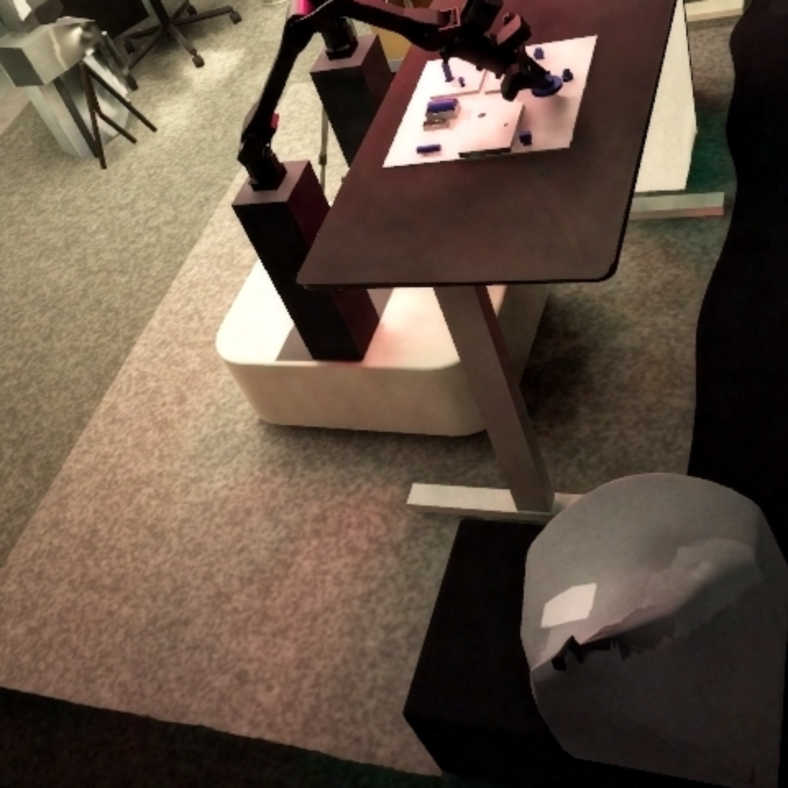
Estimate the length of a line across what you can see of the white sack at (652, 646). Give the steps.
Physical size: about 48.2 cm
Endpoints: (645, 771), (664, 473)
Apparent size = sqrt((664 - 645)^2 + (771 - 473)^2) = 299 px
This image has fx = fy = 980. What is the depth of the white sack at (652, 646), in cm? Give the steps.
Depth = focal length * physical size / apparent size = 980 * 48.2 / 299 = 158.0 cm
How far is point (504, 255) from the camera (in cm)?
171.5
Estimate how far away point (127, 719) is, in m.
2.309
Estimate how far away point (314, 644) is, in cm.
227.5
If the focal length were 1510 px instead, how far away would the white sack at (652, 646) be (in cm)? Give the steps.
Depth = focal length * physical size / apparent size = 1510 * 48.2 / 299 = 243.4 cm
